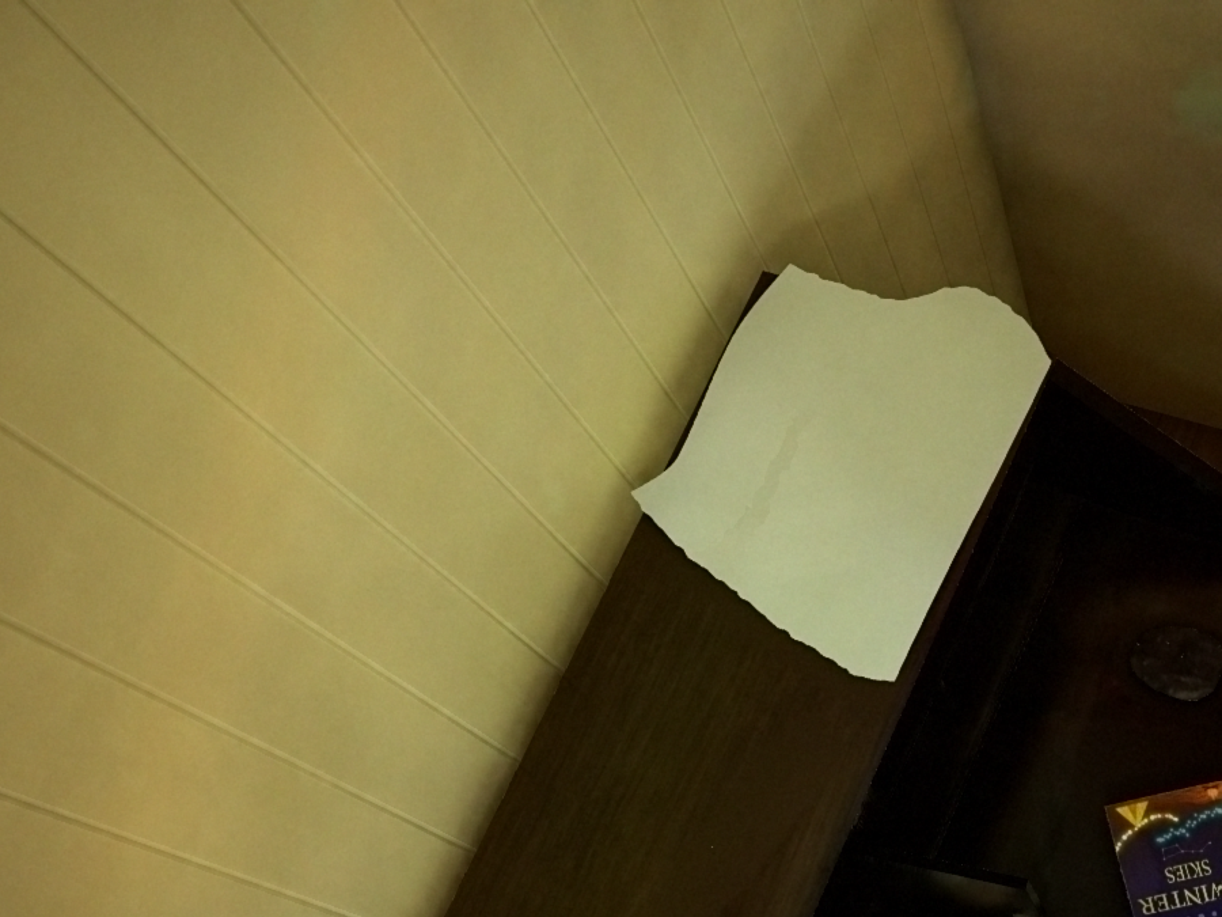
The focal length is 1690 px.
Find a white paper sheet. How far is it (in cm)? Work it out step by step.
Position in the image: (793, 470)
Opposite edges: (752, 604), (945, 288)
Apparent size = √((945 − 752)² + (604 − 288)²) = 370 px
Real size ≈ 31.4 cm
Distance from the camera = focal length × real size / apparent size = 1690 × 31.4 / 370 = 143.4 cm
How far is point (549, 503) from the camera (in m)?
1.33
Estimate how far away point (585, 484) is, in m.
1.38
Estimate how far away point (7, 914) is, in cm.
94.4
